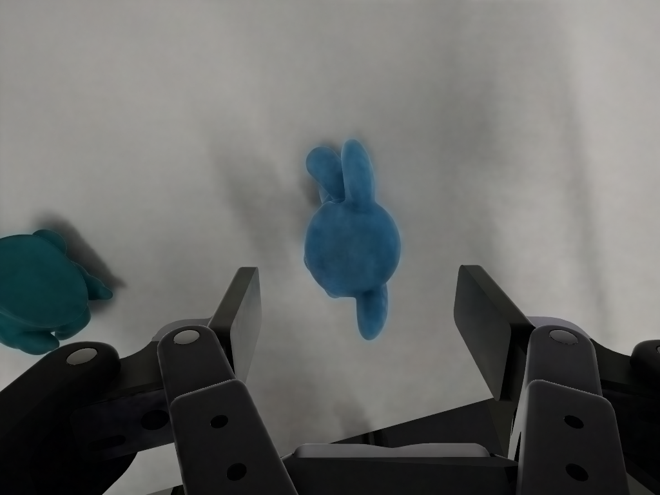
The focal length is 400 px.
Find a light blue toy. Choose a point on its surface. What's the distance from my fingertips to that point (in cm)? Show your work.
Where the fingertips would meet: at (357, 286), depth ≈ 13.4 cm
Light blue toy: at (368, 260), depth ≈ 13.9 cm
Forward = object depth - fingertip depth = 13.9 - 13.4 = 0.5 cm
Right of the fingertips ≈ 0.4 cm
Down from the fingertips ≈ -0.9 cm
Total distance = √(forward² + right² + down²) = √(0.5² + 0.4² + (-0.9)²) = 1.1 cm
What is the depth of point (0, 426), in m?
0.06
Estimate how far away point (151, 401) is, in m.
0.08
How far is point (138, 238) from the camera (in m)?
0.23
